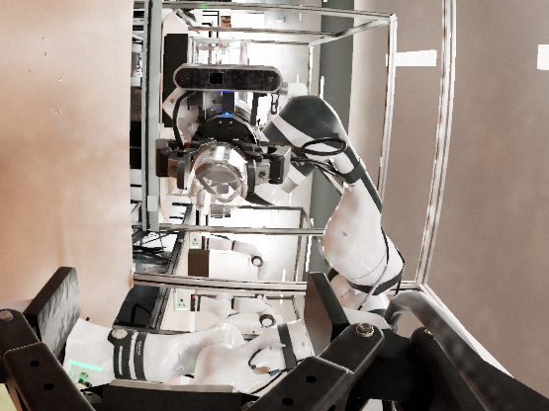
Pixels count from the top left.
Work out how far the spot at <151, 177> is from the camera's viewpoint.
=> 202.5 cm
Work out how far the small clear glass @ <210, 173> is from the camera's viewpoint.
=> 28.5 cm
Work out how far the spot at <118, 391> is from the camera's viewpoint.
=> 8.5 cm
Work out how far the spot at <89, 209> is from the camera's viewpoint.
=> 99.1 cm
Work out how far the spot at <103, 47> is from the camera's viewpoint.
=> 98.2 cm
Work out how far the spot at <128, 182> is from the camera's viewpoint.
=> 138.9 cm
